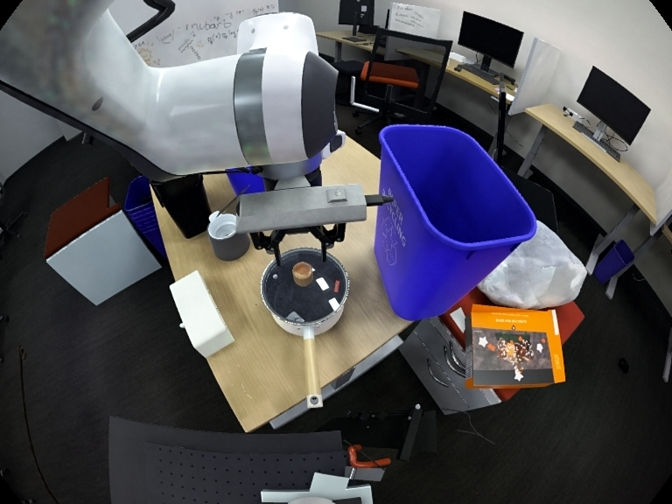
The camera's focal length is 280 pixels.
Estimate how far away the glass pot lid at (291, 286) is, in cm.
53.5
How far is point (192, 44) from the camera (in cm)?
79.1
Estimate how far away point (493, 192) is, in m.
0.428
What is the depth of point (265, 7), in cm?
83.4
